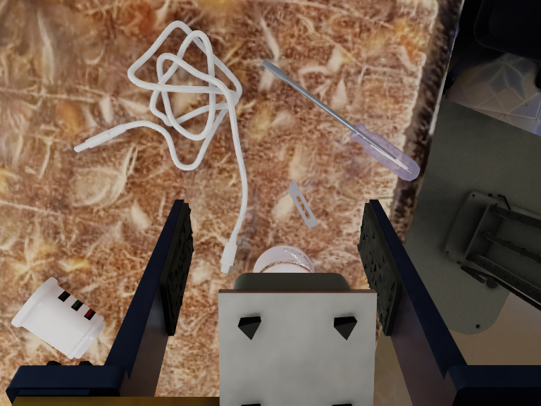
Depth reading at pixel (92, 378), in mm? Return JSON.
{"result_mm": 100}
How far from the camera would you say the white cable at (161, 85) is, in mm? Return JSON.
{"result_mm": 293}
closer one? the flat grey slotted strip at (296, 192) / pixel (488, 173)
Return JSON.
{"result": "flat grey slotted strip at (296, 192)"}
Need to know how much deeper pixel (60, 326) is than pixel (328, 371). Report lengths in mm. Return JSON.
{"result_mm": 258}
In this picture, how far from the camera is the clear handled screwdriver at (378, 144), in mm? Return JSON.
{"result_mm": 331}
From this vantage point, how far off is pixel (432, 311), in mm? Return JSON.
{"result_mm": 127}
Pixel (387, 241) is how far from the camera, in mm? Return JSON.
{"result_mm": 157}
